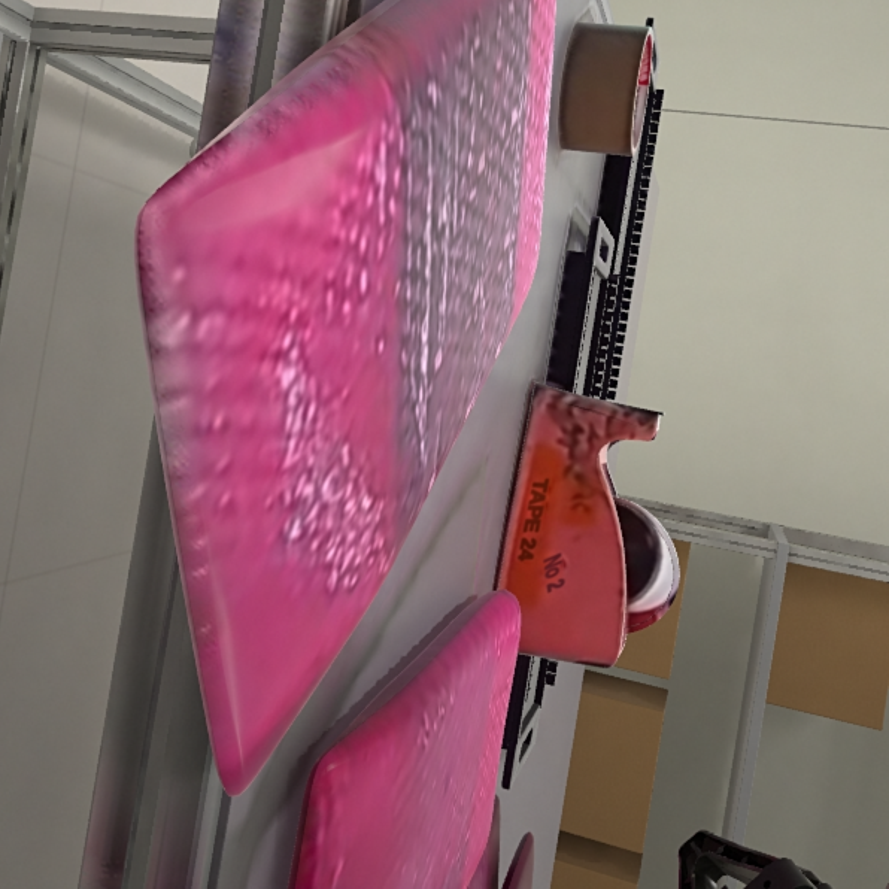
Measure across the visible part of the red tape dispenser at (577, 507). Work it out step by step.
Actual span ≈ 18.8 cm
Edge pixels: (551, 659), (596, 398)
Apparent span = √((596 − 551)² + (659 − 398)²) = 265 px
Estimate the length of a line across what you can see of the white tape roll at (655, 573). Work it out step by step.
Actual span ≈ 8.1 cm
Edge pixels: (644, 508), (653, 623)
Apparent span = √((653 − 644)² + (623 − 508)²) = 115 px
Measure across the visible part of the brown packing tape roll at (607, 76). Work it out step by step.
Actual span ≈ 8.9 cm
Edge pixels: (598, 153), (611, 24)
Apparent span = √((611 − 598)² + (153 − 24)²) = 130 px
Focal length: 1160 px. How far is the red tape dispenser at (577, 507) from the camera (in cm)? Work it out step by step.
Depth = focal length × actual span / apparent span = 1160 × 18.8 / 265 = 82.3 cm
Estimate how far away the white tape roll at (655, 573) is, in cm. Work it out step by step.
Depth = focal length × actual span / apparent span = 1160 × 8.1 / 115 = 81.7 cm
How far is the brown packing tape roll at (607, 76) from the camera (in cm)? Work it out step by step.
Depth = focal length × actual span / apparent span = 1160 × 8.9 / 130 = 79.4 cm
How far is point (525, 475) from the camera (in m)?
0.84
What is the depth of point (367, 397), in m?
0.34
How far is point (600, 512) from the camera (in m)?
0.83
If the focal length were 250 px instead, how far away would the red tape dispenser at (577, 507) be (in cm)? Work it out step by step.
Depth = focal length × actual span / apparent span = 250 × 18.8 / 265 = 17.7 cm
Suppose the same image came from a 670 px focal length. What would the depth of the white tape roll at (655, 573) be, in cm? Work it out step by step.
Depth = focal length × actual span / apparent span = 670 × 8.1 / 115 = 47.2 cm
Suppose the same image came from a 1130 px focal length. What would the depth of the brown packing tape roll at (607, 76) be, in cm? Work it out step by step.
Depth = focal length × actual span / apparent span = 1130 × 8.9 / 130 = 77.4 cm
